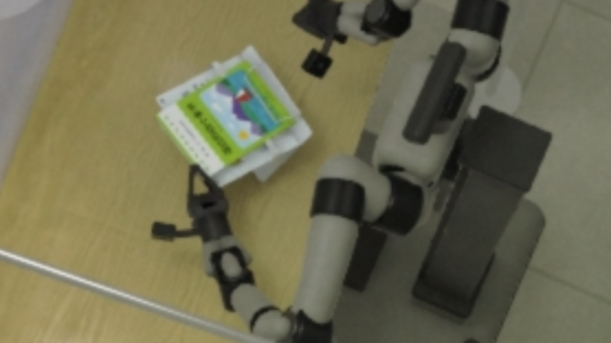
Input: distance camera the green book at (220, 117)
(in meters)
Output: 4.13
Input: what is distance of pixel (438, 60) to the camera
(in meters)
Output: 3.68
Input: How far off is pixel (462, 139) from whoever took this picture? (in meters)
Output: 3.91
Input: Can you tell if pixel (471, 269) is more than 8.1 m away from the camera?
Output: No
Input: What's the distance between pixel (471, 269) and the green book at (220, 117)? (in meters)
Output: 0.61
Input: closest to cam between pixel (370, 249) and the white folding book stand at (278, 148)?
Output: white folding book stand at (278, 148)
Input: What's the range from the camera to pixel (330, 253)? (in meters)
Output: 3.69
